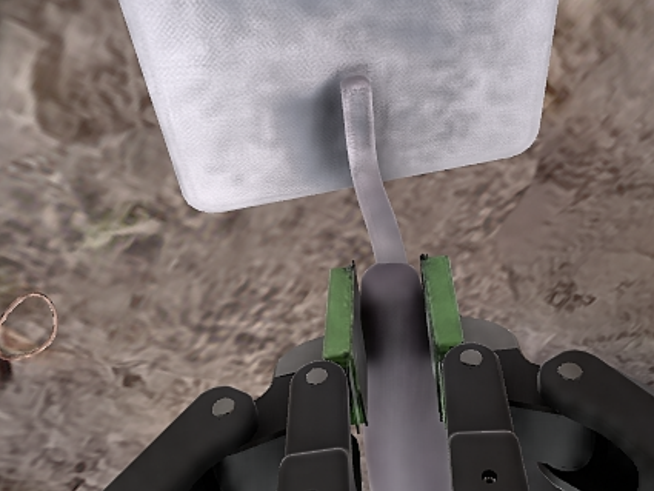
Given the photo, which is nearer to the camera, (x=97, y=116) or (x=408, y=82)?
(x=408, y=82)

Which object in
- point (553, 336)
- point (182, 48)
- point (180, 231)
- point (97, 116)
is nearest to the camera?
point (182, 48)

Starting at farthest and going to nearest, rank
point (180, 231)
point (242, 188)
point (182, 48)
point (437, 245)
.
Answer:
point (437, 245) > point (180, 231) > point (242, 188) > point (182, 48)

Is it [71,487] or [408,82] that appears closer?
[408,82]

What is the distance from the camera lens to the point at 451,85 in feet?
0.529

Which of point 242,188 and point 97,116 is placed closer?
point 242,188

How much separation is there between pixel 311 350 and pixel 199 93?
72mm

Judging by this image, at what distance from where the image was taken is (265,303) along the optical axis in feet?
1.200

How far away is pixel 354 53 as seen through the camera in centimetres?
14.9

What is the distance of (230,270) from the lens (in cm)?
34.6

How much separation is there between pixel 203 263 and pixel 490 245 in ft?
0.606

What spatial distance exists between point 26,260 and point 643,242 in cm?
39.7

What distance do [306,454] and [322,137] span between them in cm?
9.4

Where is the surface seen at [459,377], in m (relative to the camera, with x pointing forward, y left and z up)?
(0.114, -0.026, -0.026)

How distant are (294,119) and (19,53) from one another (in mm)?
159

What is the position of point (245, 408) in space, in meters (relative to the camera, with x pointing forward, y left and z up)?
(0.118, 0.016, -0.032)

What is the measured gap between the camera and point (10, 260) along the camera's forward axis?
1.073 ft

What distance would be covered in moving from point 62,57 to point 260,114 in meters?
0.147

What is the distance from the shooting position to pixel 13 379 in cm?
38.4

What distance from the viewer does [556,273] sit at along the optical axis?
400mm

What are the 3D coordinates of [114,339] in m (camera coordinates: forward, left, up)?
(0.358, 0.125, -0.055)

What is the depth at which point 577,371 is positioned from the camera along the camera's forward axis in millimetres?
108

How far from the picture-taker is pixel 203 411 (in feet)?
0.389
